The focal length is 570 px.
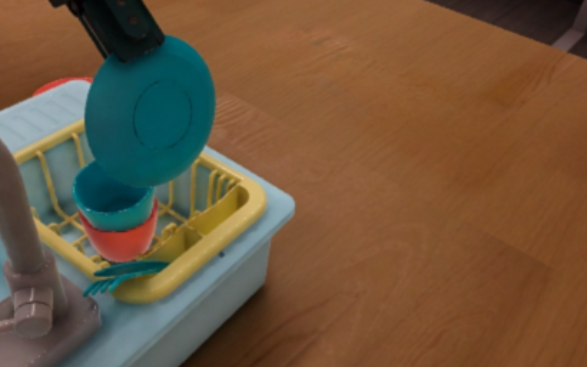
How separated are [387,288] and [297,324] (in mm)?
93

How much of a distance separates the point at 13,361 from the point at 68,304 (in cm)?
4.3

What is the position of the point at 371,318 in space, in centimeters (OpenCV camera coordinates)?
(6.6, 11.5, 48.8)

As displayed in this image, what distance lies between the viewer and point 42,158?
0.45 m

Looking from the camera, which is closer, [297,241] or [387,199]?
[297,241]

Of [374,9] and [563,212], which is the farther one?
[374,9]

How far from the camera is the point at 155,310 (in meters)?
0.35

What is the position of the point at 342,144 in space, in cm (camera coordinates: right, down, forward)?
(5.8, -4.6, 67.6)

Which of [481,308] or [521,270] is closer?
[481,308]

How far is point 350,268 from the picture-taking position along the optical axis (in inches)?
20.82

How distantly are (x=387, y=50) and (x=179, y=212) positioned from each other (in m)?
0.49

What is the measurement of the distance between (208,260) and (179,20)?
592 mm

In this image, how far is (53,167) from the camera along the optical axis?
0.47 meters

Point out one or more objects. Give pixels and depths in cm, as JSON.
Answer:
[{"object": "yellow dish rack", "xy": [186, 241], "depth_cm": 40.9}, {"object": "teal plate", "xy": [136, 142], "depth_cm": 34.9}, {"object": "red teacup", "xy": [116, 251], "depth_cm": 42.7}, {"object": "teal fork", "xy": [109, 283], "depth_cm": 32.9}]

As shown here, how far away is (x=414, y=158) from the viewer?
668mm

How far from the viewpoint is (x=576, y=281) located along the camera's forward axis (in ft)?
1.79

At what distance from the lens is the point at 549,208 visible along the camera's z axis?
2.045 ft

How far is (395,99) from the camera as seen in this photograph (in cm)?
76.3
